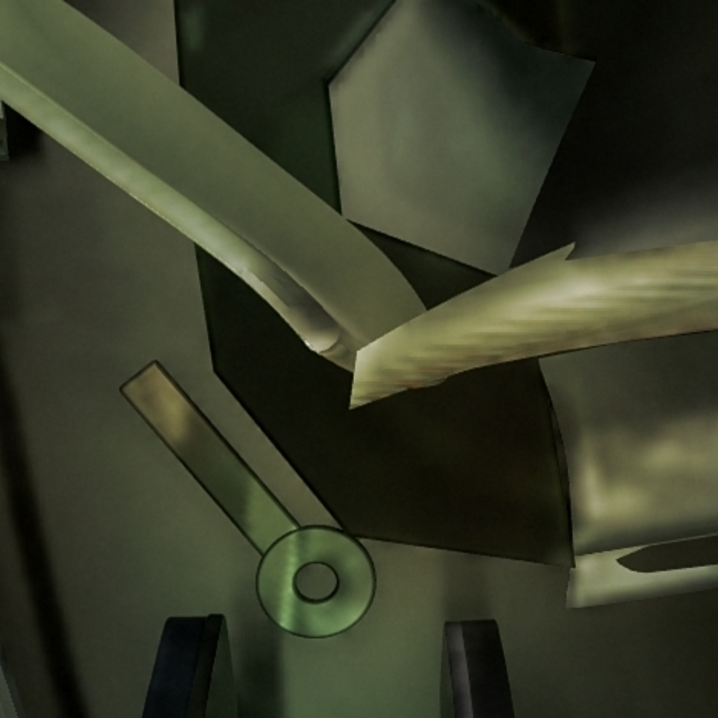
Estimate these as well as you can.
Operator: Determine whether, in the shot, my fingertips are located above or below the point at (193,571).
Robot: below
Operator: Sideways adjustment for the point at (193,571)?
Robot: left by 2.5cm
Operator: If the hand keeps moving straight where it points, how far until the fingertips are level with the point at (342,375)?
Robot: roughly 4.6cm
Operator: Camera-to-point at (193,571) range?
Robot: roughly 17.2cm
